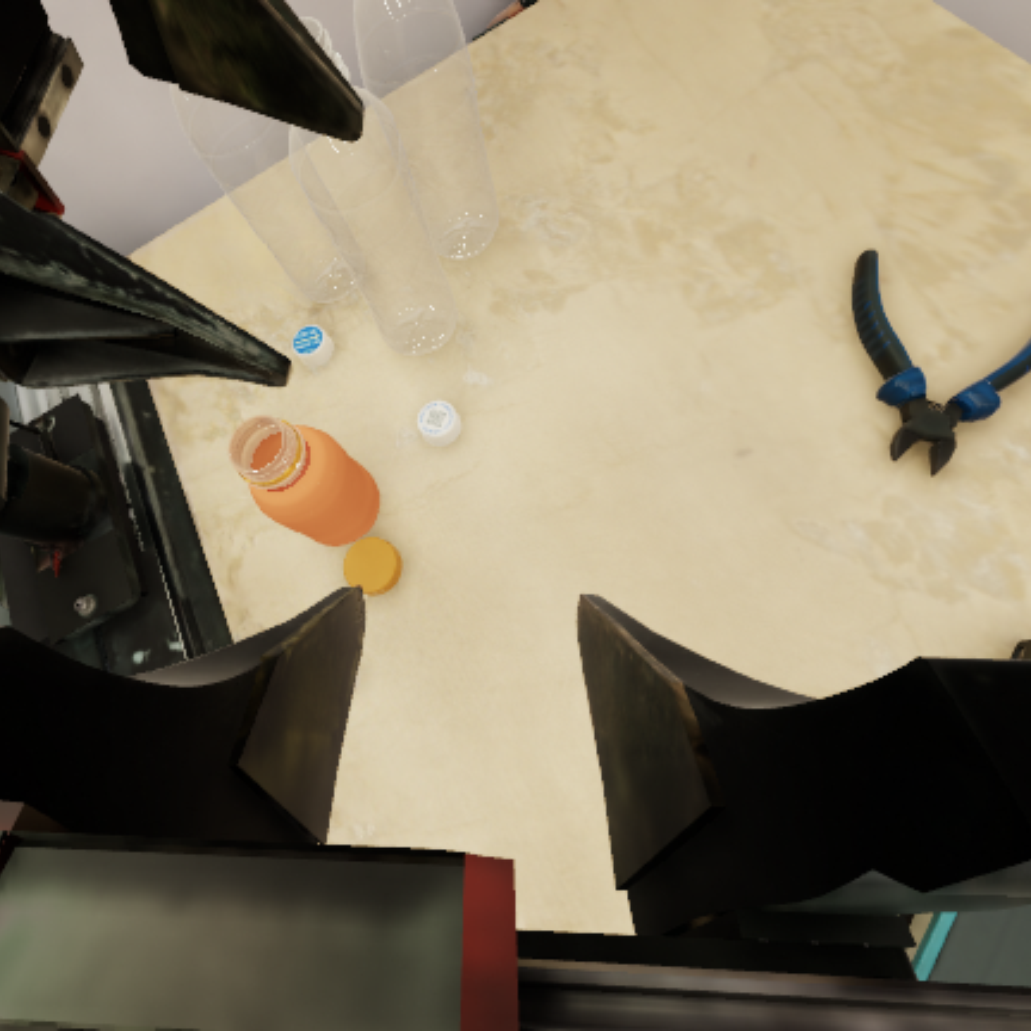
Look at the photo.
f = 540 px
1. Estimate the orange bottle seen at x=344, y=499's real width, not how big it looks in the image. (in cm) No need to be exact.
6 cm
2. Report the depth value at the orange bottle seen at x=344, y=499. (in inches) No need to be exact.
13 in
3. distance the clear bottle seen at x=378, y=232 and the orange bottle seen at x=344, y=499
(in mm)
155 mm
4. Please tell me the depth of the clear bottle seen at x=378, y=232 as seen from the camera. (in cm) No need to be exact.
30 cm
